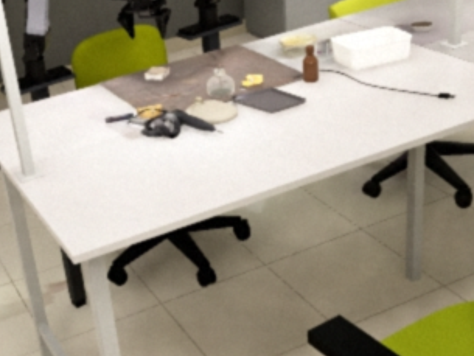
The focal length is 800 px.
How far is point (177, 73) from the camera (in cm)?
228.6
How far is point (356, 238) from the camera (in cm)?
281.2
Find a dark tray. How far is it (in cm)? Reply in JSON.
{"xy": [277, 103], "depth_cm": 199.4}
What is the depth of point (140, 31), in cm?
281.9
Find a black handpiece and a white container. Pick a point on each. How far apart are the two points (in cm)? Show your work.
Black handpiece: pixel (156, 123), depth ≈ 193.3 cm
White container: pixel (353, 55), depth ≈ 211.7 cm
Gap across the image ≈ 55.9 cm
Depth gap = 211.7 − 193.3 = 18.4 cm
Straight-line distance = √(gap across the image² + depth gap²) = √(55.9² + 18.4²) = 58.9 cm
